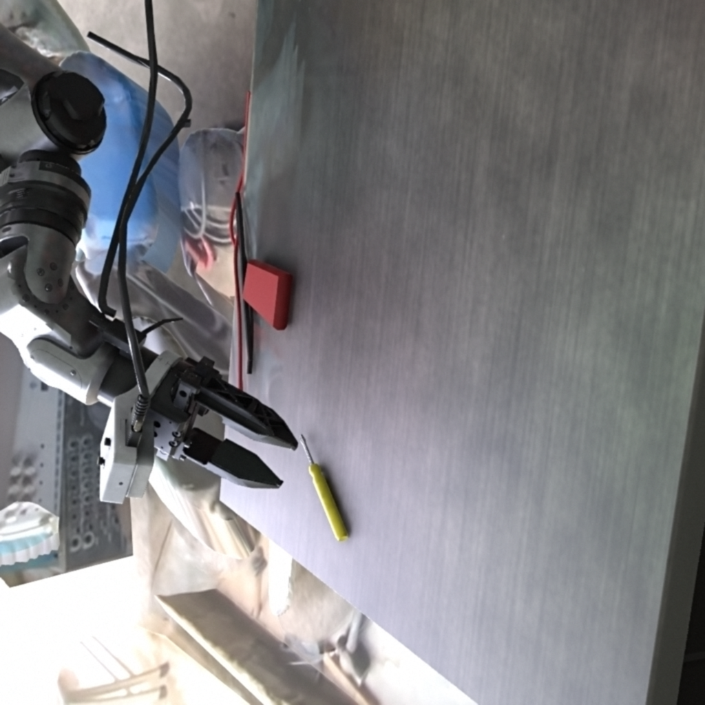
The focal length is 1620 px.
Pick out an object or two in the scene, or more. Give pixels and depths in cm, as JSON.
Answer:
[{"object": "red box", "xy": [271, 295], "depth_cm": 119.0}, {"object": "yellow screwdriver", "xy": [317, 471], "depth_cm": 115.8}]

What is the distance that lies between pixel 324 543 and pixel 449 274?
25.7 centimetres

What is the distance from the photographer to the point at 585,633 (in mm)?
908

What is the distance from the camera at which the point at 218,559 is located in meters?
3.09

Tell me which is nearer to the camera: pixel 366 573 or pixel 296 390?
pixel 366 573

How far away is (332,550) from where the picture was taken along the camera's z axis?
1.16 m

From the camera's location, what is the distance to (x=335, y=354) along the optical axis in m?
1.14

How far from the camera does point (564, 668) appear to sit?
3.039 feet

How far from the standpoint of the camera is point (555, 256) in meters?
0.91

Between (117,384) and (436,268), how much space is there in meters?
0.25

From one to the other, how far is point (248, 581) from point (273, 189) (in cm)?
186.6

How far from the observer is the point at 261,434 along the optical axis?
1108 millimetres

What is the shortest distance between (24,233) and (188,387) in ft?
0.52

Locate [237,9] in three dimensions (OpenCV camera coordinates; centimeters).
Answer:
(-20.6, -61.6, 290.4)

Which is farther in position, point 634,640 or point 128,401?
point 128,401

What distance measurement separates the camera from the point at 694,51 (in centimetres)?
80.8

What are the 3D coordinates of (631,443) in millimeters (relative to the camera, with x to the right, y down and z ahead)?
(149, 48, 865)

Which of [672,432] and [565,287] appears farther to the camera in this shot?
[565,287]
